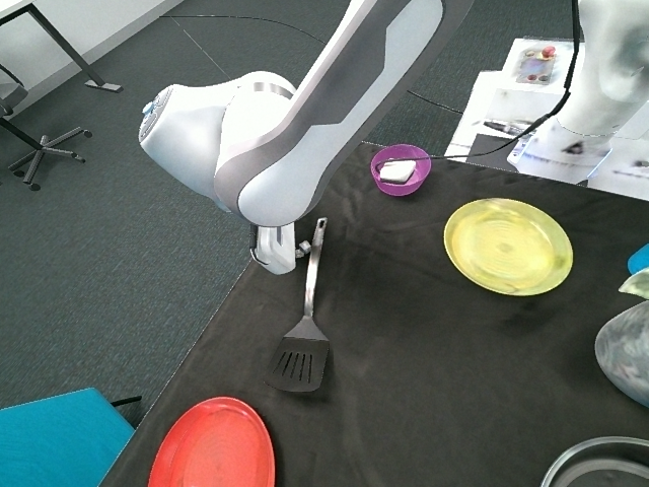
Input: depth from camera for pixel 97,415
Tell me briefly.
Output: Roughly 73.7 centimetres from the viewpoint.
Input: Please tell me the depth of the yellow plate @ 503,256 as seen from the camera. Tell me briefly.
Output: About 41.8 centimetres from the camera.
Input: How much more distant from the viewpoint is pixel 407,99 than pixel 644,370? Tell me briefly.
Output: It's 129.6 centimetres farther away.
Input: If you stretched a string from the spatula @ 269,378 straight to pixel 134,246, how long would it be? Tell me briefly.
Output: About 144.2 centimetres.
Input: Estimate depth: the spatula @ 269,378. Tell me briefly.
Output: Maybe 35.3 centimetres.
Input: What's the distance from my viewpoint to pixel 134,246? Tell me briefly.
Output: Roughly 138.8 centimetres from the viewpoint.
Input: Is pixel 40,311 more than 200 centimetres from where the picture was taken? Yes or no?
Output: no
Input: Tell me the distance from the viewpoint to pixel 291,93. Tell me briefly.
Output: Around 26.6 centimetres.
